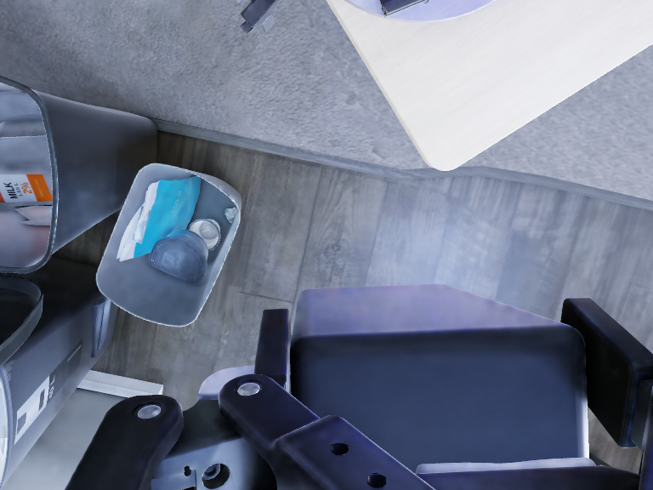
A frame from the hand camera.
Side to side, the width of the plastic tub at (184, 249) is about eleven centimetres.
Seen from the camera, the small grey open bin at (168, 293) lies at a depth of one hundred seventeen centimetres.
